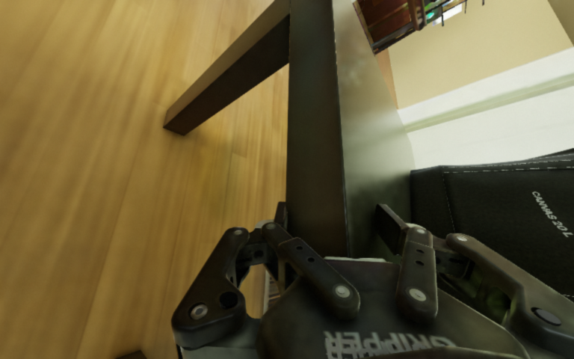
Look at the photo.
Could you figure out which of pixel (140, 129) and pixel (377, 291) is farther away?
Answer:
Pixel (140, 129).
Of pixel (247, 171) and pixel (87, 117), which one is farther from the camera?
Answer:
Pixel (247, 171).
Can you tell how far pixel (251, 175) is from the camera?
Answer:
64.9cm.
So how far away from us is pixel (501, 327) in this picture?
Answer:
6.3cm.
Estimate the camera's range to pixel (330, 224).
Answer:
12.1cm.
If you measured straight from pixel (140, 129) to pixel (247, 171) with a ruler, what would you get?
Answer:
30.1cm.
